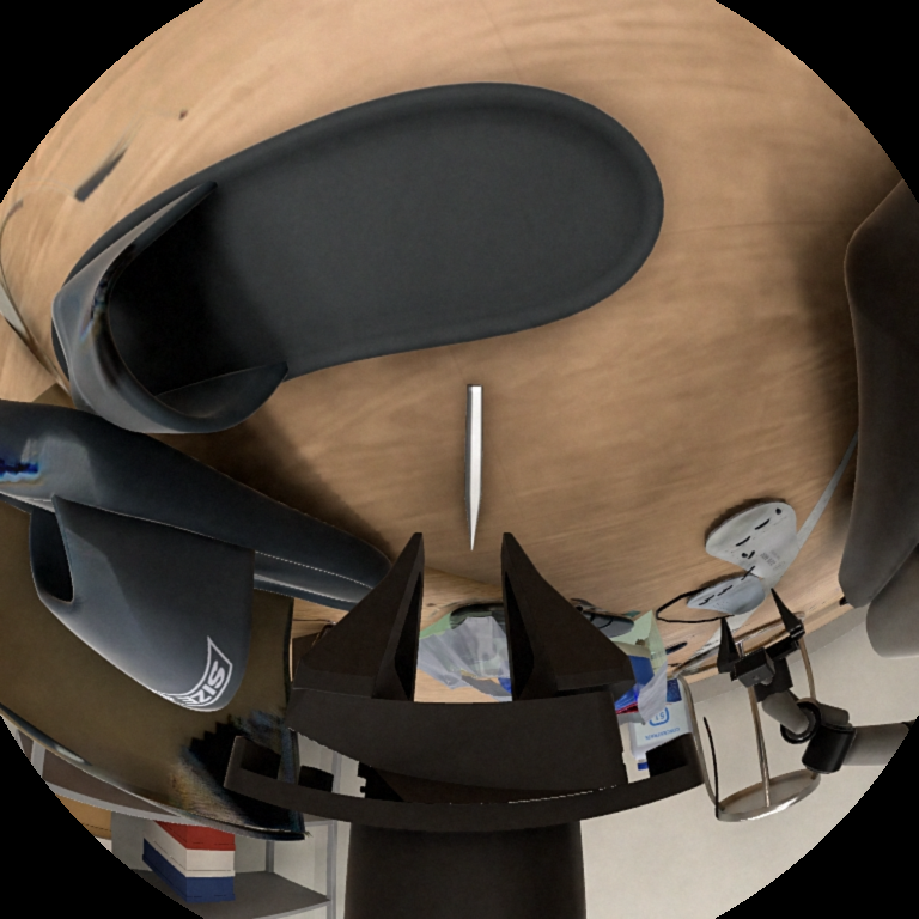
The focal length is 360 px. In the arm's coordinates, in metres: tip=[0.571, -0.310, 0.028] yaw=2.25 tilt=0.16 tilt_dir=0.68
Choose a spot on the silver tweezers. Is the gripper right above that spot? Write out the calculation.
Silver tweezers: pixel (476, 472)
Going straight down, the gripper lands at: (462, 454)
Offset right in the image ≈ 0.008 m
Offset up in the image ≈ -0.005 m
Image right, in the arm's axes = (cos(yaw), sin(yaw)) = (cos(2.25), sin(2.25)) = (-0.628, 0.778)
Image up, in the arm's axes = (-sin(yaw), cos(yaw)) = (-0.778, -0.628)
Move = offset right · image right + offset up · image up = 0.008 · (-0.628, 0.778) + (-0.005) · (-0.778, -0.628) = (-0.001, 0.009) m
New position = tip + move = (0.571, -0.310) + (-0.001, 0.009) = (0.570, -0.301) m
Length of the move = √((-0.001)² + 0.009²) = 0.009 m
Lined up (within 0.02 m)? 0.009 < 0.02, so yes
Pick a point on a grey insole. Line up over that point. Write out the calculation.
Grey insole: pixel (760, 545)
Going straight down, the gripper lands at: (462, 454)
Offset right in the image ≈ 0.286 m
Offset up in the image ≈ -0.114 m
Image right, in the arm's axes = (cos(yaw), sin(yaw)) = (cos(2.25), sin(2.25)) = (-0.628, 0.778)
Image up, in the arm's axes = (-sin(yaw), cos(yaw)) = (-0.778, -0.628)
Move = offset right · image right + offset up · image up = 0.286 · (-0.628, 0.778) + (-0.114) · (-0.778, -0.628) = (-0.091, 0.294) m
New position = tip + move = (0.571, -0.310) + (-0.091, 0.294) = (0.480, -0.016) m
Length of the move = √((-0.091)² + 0.294²) = 0.308 m
Lined up before moving (within 0.02 m)? 0.308 ≥ 0.02, so no
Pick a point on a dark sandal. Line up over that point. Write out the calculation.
Dark sandal: pixel (287, 259)
Going straight down, the gripper lands at: (462, 454)
Offset right in the image ≈ -0.054 m
Offset up in the image ≈ 0.103 m
Image right, in the arm's axes = (cos(yaw), sin(yaw)) = (cos(2.25), sin(2.25)) = (-0.628, 0.778)
Image up, in the arm's axes = (-sin(yaw), cos(yaw)) = (-0.778, -0.628)
Move = offset right · image right + offset up · image up = -0.054 · (-0.628, 0.778) + 0.103 · (-0.778, -0.628) = (-0.046, -0.107) m
New position = tip + move = (0.571, -0.310) + (-0.046, -0.107) = (0.525, -0.417) m
Length of the move = √((-0.046)² + (-0.107)²) = 0.116 m
Lined up before moving (within 0.02 m)? 0.116 ≥ 0.02, so no
